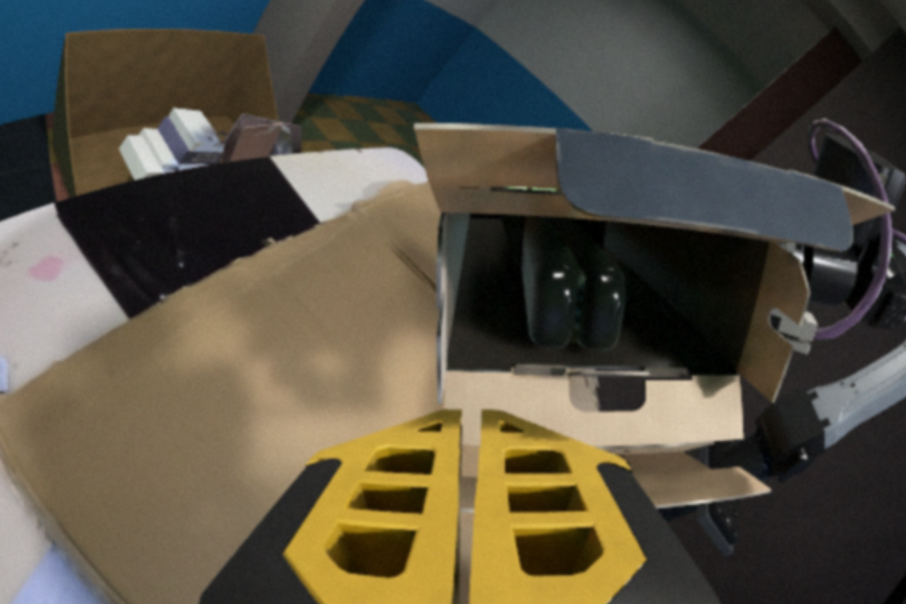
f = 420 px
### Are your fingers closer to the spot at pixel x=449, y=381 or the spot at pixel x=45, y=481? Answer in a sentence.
Considering the spot at pixel x=449, y=381 and the spot at pixel x=45, y=481, the one nearest the gripper tips turns out to be the spot at pixel x=449, y=381.

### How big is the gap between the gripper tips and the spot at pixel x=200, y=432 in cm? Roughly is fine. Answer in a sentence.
The distance from the fingertips to the spot at pixel x=200, y=432 is 31cm.

